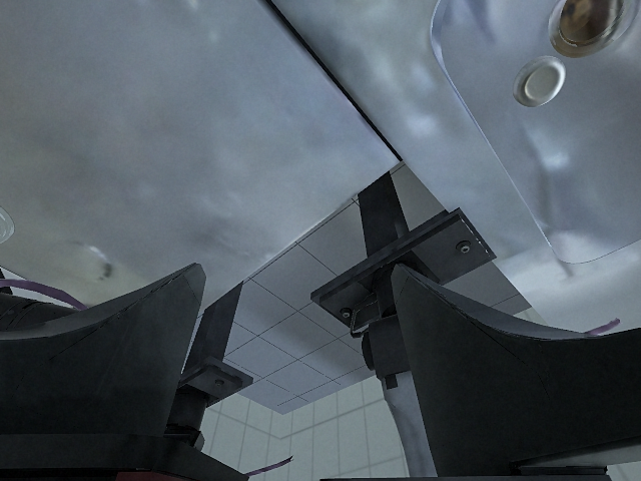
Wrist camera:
Prompt: If I'm looking through this camera, how far away is the surface at (549, 8)? (Unit: inches)
Response: 16.3

Prompt: Estimate the true distance between the surface at (605, 328) and the surface at (124, 393). (Unit: inches)
Response: 15.0

Prompt: Guess how far the surface at (39, 409) is from the lens. (Unit: inches)
Response: 2.5

Prompt: How far off is the surface at (600, 375) from whoever took this picture? (Unit: inches)
Response: 1.9

Prompt: Please tell me the depth of the surface at (624, 87) as seen from the camera. (Unit: inches)
Response: 18.5

Prompt: Using depth, how far is the surface at (600, 375) from the surface at (39, 409)? (Unit: inches)
Response: 3.8

Prompt: Estimate the distance that separates the surface at (624, 87) and the surface at (549, 8). (Unit: inches)
Response: 6.8

